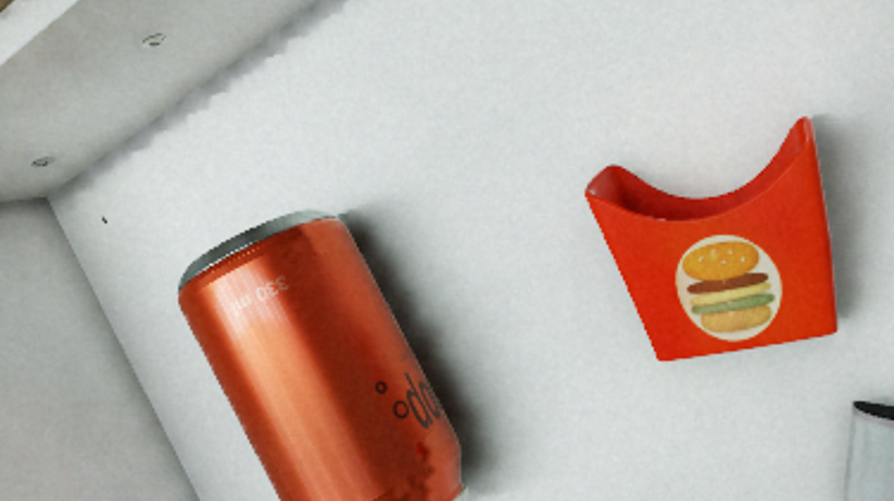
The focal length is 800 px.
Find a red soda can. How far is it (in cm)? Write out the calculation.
Pixel: (296, 274)
Edges: (244, 431), (408, 345)
Span in pixels = √((408 − 244)² + (431 − 345)²) = 185 px
Real span ≈ 6.3 cm
Distance = focal length × real span ÷ span in pixels = 800 × 6.3 ÷ 185 = 27.2 cm
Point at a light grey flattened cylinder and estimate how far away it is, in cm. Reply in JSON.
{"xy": [890, 471], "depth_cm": 26.2}
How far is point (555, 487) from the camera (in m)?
0.316
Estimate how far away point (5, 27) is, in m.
0.247
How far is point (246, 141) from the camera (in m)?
0.337
